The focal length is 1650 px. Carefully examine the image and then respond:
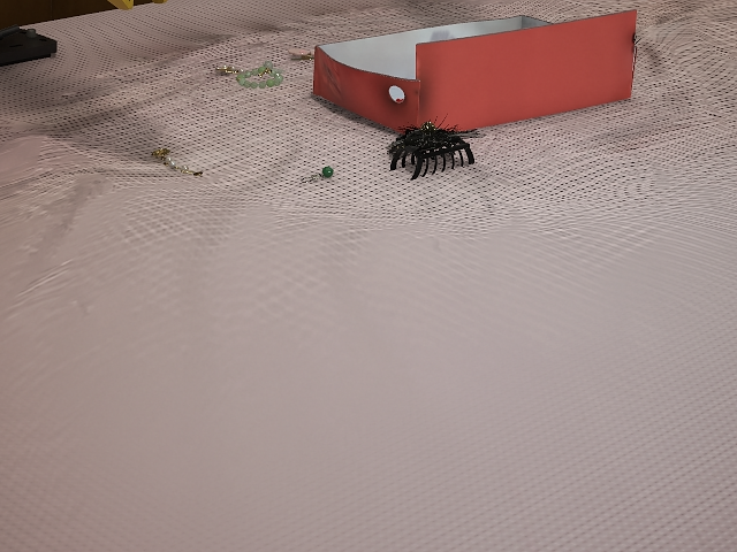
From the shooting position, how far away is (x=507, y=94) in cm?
155.4

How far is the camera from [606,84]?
163.3cm

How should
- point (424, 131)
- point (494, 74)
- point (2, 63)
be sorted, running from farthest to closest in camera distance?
point (2, 63) → point (494, 74) → point (424, 131)

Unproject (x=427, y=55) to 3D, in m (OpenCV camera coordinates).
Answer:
(0.053, -0.199, 1.483)

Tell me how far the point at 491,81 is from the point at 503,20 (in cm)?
23.0

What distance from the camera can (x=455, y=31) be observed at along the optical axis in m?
1.713

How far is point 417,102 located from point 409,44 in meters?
0.206

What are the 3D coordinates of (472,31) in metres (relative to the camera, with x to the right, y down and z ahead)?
(0.109, -0.257, 1.727)

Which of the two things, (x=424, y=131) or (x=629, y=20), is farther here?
(x=629, y=20)

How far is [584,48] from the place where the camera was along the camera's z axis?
1.596m

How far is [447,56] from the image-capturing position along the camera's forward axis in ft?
4.907

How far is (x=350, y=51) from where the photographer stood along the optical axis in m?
1.631

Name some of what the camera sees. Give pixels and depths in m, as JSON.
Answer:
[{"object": "green beaded bracelet", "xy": [278, 77], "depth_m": 1.648}]

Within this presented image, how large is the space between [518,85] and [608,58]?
119mm

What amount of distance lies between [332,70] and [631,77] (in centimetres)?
31.1

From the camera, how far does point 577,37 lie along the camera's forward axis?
1585mm

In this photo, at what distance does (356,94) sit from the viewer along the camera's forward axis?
5.090 feet

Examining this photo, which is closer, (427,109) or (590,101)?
(427,109)
